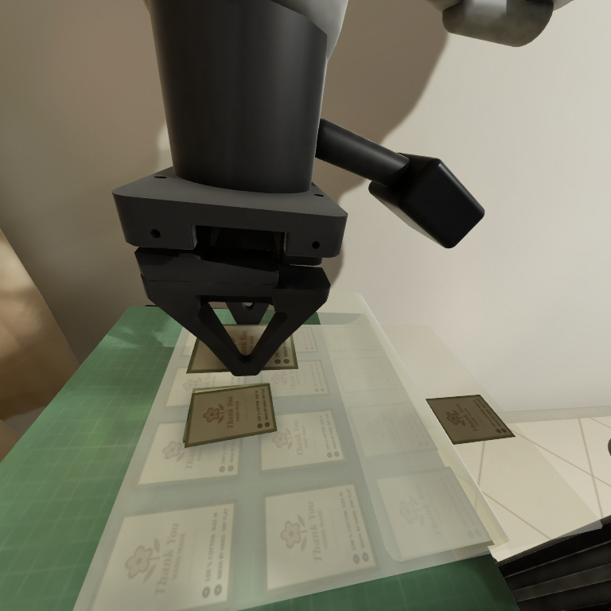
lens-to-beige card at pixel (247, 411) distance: 0.20 meters.
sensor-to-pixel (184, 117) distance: 0.08 meters.
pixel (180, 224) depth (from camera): 0.07 meters.
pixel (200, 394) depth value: 0.20 meters.
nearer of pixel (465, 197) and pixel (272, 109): Pixel (272, 109).
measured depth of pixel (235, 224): 0.07 meters.
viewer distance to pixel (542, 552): 0.44 meters.
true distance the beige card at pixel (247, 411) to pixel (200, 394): 0.04 meters.
